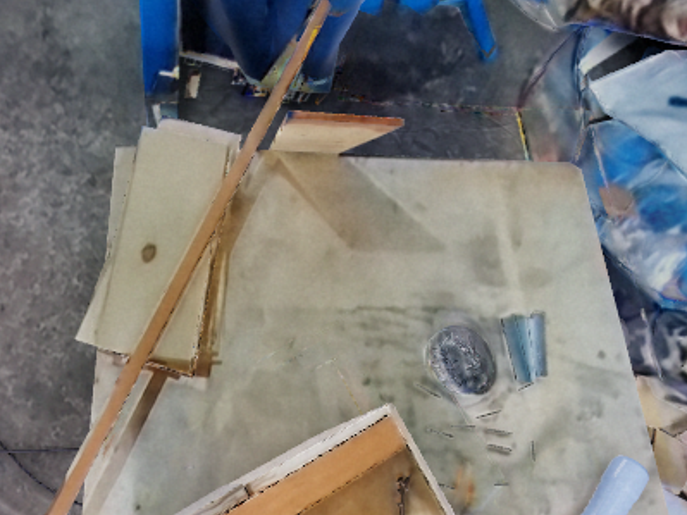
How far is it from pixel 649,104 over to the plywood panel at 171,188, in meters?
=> approx. 1.5 meters
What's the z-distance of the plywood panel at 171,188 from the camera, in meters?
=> approx. 1.0 meters
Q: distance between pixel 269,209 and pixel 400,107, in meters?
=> approx. 1.0 meters
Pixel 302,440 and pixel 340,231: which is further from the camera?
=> pixel 340,231
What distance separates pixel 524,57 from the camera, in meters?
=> approx. 2.1 meters
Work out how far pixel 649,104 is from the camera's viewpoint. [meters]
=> approx. 1.8 meters
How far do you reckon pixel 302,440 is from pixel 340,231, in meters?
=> approx. 0.4 meters
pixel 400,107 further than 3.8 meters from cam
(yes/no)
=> no
